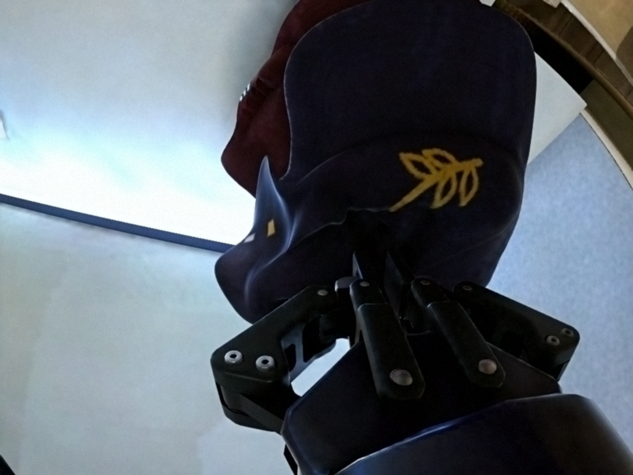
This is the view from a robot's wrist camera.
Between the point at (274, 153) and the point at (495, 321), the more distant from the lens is the point at (274, 153).
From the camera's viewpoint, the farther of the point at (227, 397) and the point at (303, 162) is the point at (303, 162).
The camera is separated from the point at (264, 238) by 196 millimeters.
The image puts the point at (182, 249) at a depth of 415 millimeters.
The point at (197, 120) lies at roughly 292 millimeters from the camera.
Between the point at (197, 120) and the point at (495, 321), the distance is 315 millimeters.
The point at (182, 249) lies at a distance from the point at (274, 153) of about 260 millimeters.
